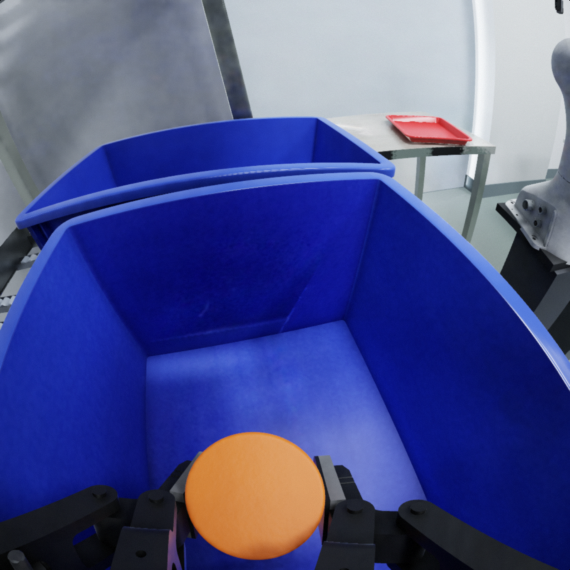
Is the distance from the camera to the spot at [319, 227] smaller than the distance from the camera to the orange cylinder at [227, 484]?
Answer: no
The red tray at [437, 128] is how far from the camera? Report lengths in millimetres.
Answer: 890 mm
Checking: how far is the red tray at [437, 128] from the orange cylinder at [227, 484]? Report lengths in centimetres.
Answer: 125.5 cm
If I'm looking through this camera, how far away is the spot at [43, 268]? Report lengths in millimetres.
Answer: 170 mm
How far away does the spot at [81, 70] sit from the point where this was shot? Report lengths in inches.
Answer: 16.3 in
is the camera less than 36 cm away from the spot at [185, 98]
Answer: no
